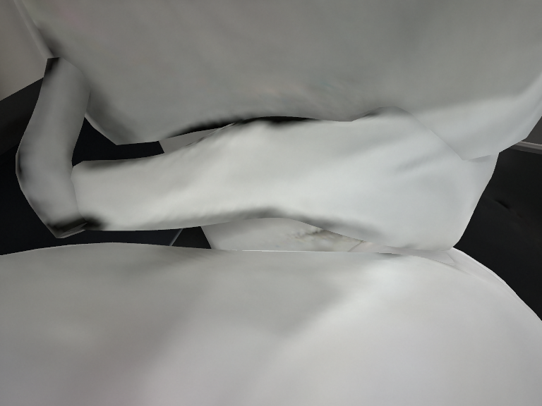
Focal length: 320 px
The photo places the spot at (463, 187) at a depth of 7.6 centimetres.
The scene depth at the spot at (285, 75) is 6.7 centimetres.
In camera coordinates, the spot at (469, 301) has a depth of 6.4 centimetres.
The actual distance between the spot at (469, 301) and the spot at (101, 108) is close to 9.0 centimetres.
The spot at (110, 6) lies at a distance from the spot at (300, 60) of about 4.0 centimetres.
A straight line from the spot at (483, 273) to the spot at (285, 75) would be 6.8 centimetres long.
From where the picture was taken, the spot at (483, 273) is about 8.0 centimetres away.
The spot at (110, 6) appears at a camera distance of 6.4 centimetres.
